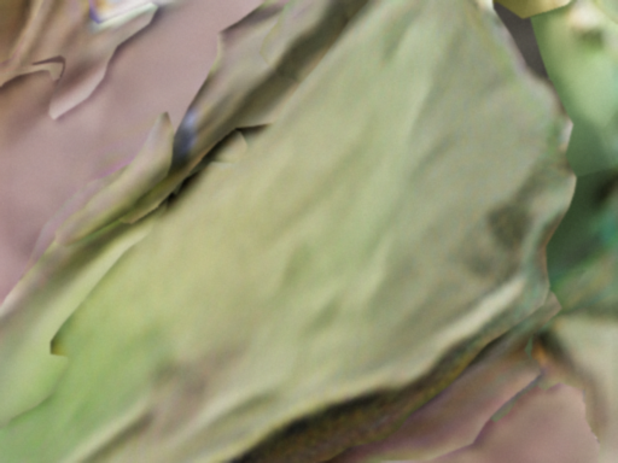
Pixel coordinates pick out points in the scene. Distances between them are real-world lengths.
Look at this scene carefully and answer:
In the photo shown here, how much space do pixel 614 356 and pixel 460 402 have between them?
2.25 inches

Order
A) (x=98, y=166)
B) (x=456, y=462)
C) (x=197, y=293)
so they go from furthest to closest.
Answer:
(x=98, y=166) → (x=197, y=293) → (x=456, y=462)

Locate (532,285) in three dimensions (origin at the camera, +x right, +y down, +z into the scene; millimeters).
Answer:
(75, 18, 596)

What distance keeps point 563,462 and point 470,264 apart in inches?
2.96

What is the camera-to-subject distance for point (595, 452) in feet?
2.011

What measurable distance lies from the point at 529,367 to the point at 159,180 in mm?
169

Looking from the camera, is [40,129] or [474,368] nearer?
[474,368]

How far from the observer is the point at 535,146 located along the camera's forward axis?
0.622 m

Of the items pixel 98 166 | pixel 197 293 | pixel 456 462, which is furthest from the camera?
pixel 98 166

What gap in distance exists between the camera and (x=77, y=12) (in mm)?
793

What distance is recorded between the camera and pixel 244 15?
0.772 m

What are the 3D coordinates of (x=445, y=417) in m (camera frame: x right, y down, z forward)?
(0.048, 0.065, 0.622)

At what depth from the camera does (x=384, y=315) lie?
0.627 meters

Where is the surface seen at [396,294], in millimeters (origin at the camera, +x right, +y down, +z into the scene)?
(31, 22, 630)

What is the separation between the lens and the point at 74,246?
706 mm

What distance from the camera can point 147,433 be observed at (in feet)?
2.111

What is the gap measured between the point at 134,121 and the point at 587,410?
0.242 meters

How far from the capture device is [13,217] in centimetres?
73.8

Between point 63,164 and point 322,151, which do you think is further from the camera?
point 63,164

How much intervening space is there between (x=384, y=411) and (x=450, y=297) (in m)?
0.047

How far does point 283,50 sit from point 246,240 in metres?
0.091

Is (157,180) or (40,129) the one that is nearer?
(157,180)

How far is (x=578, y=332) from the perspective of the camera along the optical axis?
0.636 metres
